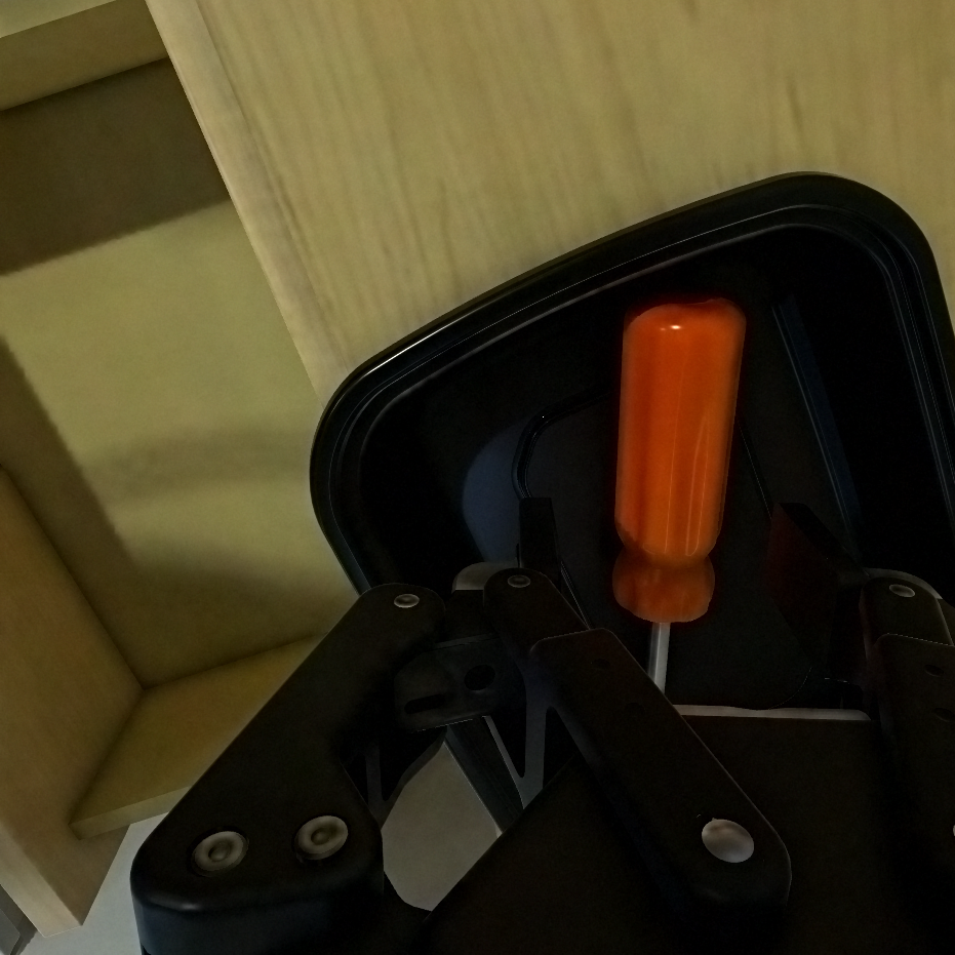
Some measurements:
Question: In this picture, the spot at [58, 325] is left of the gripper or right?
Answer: Left.

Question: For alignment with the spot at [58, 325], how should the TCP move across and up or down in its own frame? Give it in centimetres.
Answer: Left: 26.2 centimetres and up: 1.4 centimetres.

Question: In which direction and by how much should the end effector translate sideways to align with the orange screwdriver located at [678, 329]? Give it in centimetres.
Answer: Right: 0.5 centimetres.

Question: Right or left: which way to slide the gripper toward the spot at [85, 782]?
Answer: Left.

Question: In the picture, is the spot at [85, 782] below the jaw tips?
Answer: Yes.

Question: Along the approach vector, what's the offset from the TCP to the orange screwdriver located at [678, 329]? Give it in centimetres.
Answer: Around 1.3 centimetres.

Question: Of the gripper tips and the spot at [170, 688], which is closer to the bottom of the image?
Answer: The spot at [170, 688].

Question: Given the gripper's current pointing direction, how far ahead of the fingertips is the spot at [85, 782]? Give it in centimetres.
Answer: Around 14.1 centimetres.

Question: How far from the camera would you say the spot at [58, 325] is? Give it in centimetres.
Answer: Around 36.0 centimetres.

